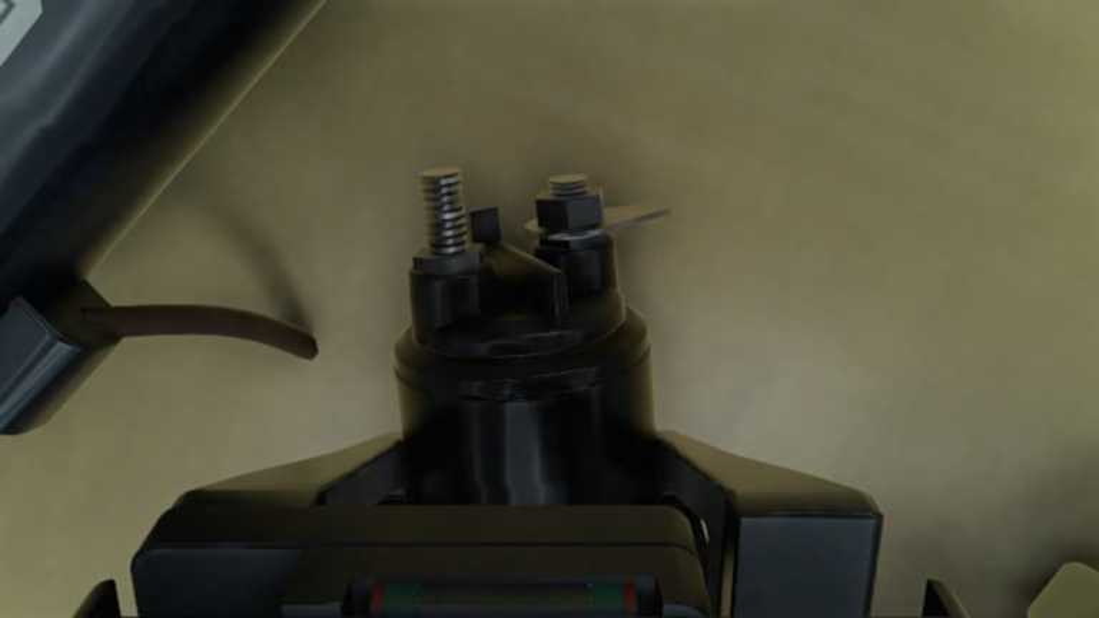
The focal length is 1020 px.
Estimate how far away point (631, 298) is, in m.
0.220
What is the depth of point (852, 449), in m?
0.230
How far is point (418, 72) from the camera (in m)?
0.205
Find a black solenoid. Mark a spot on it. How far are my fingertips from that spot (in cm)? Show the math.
Where the fingertips would meet: pixel (533, 458), depth ≈ 20.9 cm
Black solenoid: pixel (548, 361), depth ≈ 17.5 cm
Ahead = object depth - fingertip depth = 17.5 - 20.9 = -3.4 cm
Right of the fingertips ≈ 0.3 cm
Down from the fingertips ≈ -2.2 cm
Total distance = √(ahead² + right² + down²) = √((-3.4)² + 0.3² + (-2.2)²) = 4.1 cm
